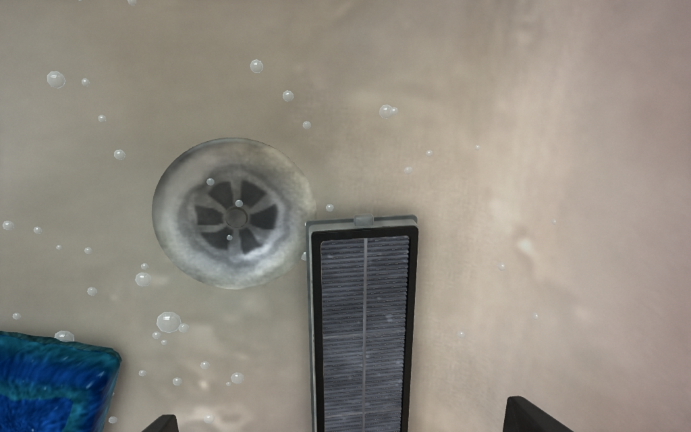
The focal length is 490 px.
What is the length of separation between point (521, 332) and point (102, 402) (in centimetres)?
18.0

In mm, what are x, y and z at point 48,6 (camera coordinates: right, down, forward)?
(-104, -73, 173)

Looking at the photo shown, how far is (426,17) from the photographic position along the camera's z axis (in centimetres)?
19.2

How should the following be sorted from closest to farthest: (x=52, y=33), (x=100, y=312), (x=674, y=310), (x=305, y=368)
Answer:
(x=674, y=310)
(x=52, y=33)
(x=100, y=312)
(x=305, y=368)

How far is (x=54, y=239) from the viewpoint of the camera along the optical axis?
0.662 feet

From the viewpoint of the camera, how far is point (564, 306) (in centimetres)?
18.3

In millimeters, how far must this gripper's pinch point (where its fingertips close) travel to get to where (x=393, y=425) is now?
154

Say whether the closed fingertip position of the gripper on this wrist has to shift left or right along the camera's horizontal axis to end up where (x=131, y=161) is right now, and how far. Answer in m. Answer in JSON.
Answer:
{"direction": "left", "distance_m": 0.085}

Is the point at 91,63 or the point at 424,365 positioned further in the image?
the point at 424,365

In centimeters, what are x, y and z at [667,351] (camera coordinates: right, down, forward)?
(9.1, 3.8, 14.0)

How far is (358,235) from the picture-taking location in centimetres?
20.6

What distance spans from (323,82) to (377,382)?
14.1cm

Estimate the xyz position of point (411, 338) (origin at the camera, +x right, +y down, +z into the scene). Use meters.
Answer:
(0.030, 0.057, 0.229)

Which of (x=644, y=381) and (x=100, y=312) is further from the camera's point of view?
(x=100, y=312)

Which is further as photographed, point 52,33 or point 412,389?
point 412,389

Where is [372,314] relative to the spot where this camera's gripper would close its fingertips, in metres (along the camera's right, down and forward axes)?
(0.013, -0.002, 0.114)

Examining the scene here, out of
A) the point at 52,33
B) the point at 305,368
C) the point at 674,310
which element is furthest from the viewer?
the point at 305,368

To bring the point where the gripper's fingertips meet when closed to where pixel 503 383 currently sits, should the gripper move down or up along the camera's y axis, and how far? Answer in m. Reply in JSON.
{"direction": "down", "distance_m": 0.028}

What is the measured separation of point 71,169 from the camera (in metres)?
0.194

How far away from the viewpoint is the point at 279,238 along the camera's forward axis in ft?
0.720

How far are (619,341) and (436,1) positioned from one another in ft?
0.450

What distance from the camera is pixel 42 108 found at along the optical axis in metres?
0.184

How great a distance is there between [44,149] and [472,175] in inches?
6.73

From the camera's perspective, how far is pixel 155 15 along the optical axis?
0.181 m

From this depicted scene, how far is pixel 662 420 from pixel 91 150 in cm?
21.5

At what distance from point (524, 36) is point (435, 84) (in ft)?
0.121

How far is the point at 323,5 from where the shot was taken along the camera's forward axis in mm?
187
